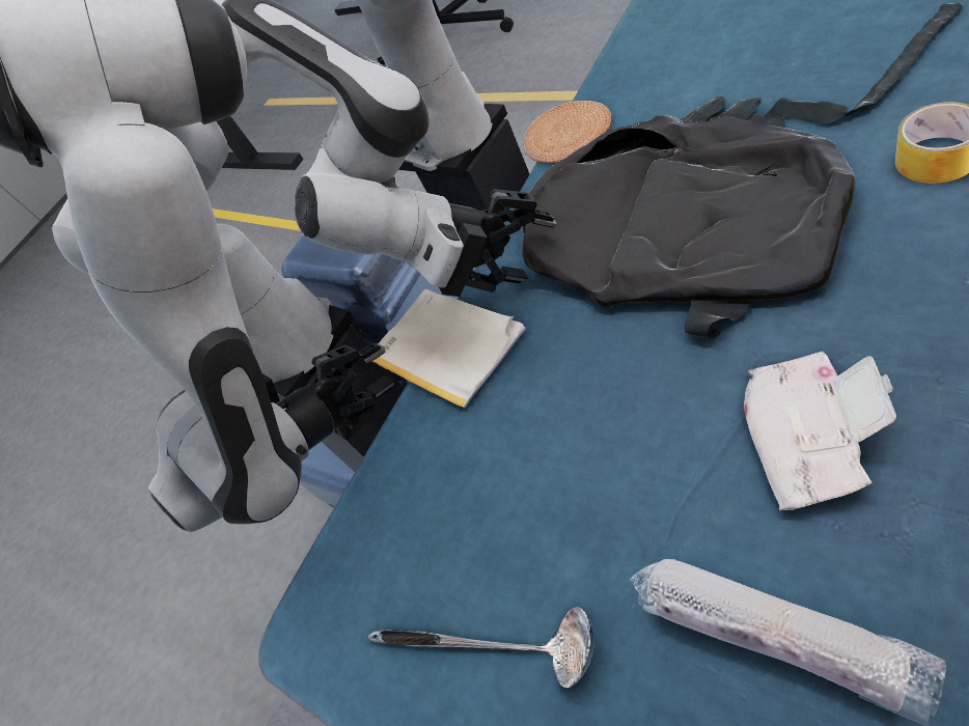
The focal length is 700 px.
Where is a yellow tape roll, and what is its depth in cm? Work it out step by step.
Pixel: (915, 128)
Edges: (935, 183), (946, 101)
Span in pixels = √((946 - 935)² + (183 - 101)²) = 83 px
Real span ≈ 10.3 cm
Distance from the camera = focal length · real span / span in pixels = 700 · 10.3 / 83 = 86.9 cm
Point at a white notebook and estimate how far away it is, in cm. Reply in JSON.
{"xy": [424, 355], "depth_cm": 100.7}
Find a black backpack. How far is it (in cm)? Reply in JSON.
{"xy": [699, 182], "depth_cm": 97.8}
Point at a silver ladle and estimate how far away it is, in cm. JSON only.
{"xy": [569, 655], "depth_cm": 69.7}
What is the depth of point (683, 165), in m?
1.00
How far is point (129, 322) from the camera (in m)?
0.59
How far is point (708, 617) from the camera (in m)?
0.63
